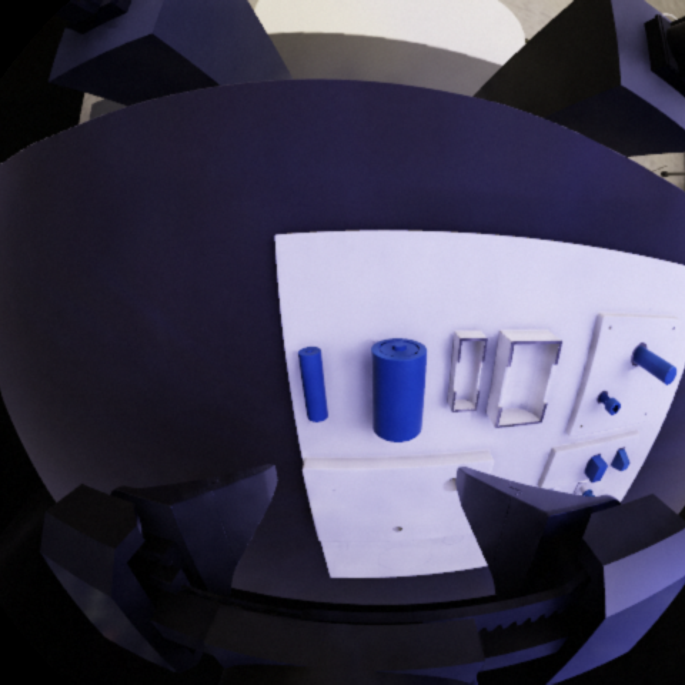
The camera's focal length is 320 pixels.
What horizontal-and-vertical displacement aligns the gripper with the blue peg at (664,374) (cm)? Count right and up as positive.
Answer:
(22, 3)
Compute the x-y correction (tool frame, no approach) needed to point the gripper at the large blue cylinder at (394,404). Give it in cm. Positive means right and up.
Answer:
(2, 2)
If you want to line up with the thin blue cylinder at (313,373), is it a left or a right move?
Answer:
left
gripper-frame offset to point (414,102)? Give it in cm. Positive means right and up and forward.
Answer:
(3, 20, 4)
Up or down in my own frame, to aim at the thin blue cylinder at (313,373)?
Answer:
up
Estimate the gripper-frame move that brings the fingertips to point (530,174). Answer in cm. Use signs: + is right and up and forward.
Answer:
(10, 16, 6)
